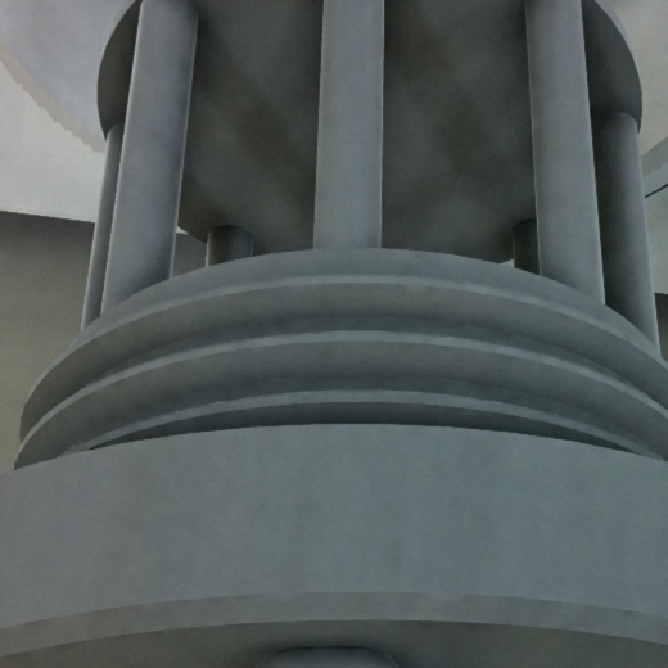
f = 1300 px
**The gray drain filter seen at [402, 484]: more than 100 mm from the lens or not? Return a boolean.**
false

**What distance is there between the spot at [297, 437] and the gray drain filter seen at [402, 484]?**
6 mm

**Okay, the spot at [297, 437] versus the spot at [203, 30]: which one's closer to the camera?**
the spot at [297, 437]

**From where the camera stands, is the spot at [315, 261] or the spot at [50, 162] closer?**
the spot at [315, 261]

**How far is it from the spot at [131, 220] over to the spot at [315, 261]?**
17 mm

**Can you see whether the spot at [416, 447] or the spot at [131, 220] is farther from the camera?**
the spot at [131, 220]

